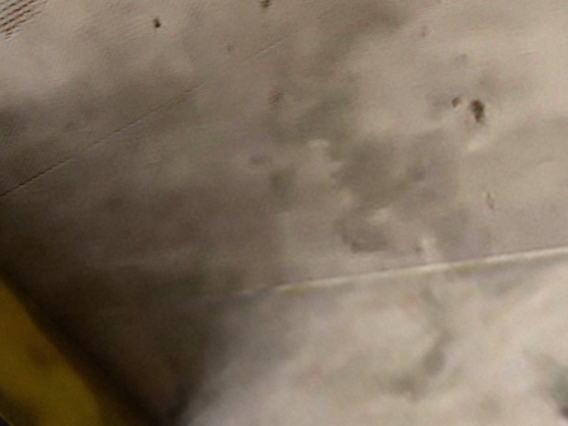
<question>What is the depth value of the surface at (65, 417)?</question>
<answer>241 mm</answer>
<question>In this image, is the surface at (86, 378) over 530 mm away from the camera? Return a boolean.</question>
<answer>false</answer>
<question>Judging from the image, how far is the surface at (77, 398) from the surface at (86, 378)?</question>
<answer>13 mm</answer>
